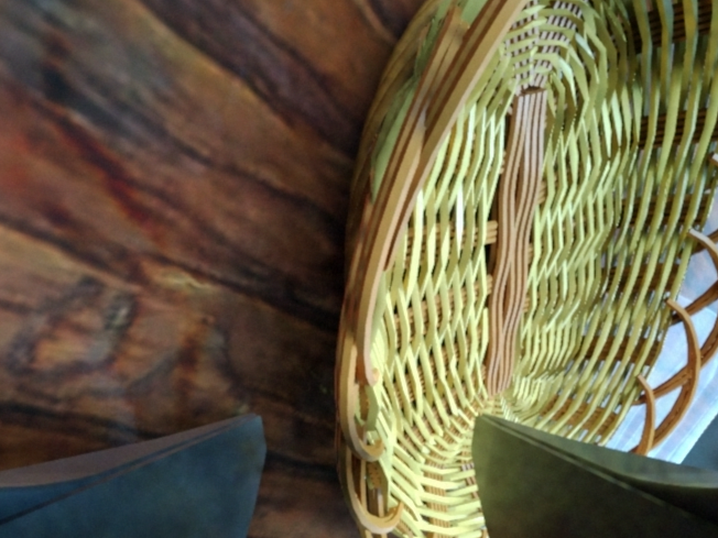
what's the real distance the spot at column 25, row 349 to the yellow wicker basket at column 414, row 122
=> 9 centimeters
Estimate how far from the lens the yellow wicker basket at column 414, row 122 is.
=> 7 centimeters
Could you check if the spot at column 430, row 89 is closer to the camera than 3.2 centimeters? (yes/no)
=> no
